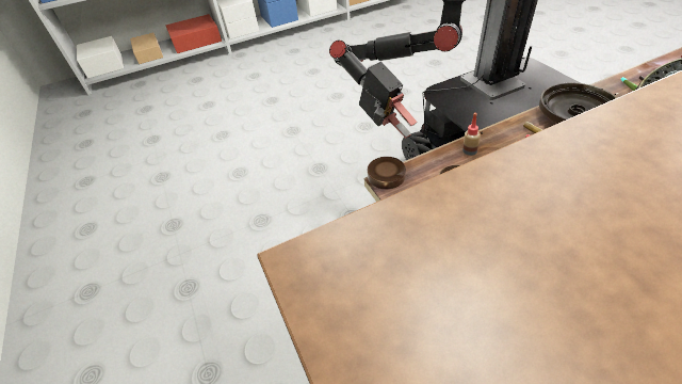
**Question:** Which is further off, the spot at pixel x=297, y=116 or the glue bottle @ x=472, y=147?
**Answer:** spot at pixel x=297, y=116

**Question:** Find the distance between the spot at pixel x=147, y=99 and the camera. Use feet. Just the number.
**Answer:** 7.5

**Question:** Pick the farther one: the spot at pixel x=257, y=344 or the spot at pixel x=607, y=249.
**Answer:** spot at pixel x=257, y=344

**Question:** If I'm looking through this camera, how far away is the spot at pixel x=234, y=226 (feet)? Just the number.
**Answer:** 5.1

**Question:** Which one is more distant from the lens: the spot at pixel x=75, y=348 or the spot at pixel x=402, y=321?
**Answer:** spot at pixel x=75, y=348

**Question:** What is the distance between the glue bottle @ x=472, y=147 and the spot at pixel x=607, y=249, measured point to point (feet)? Just the number.
**Answer:** 2.1

